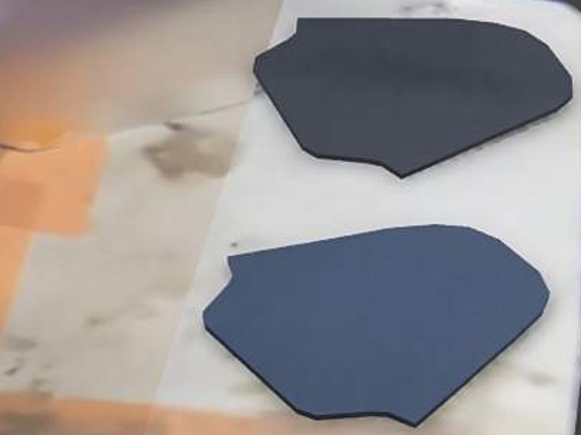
the spot at pixel (453, 152) depth: 4.3 ft.
the spot at pixel (453, 152) / the spot at pixel (444, 330) distance: 0.4 ft.
sensor-to-spot at pixel (544, 422) distance: 3.9 ft.
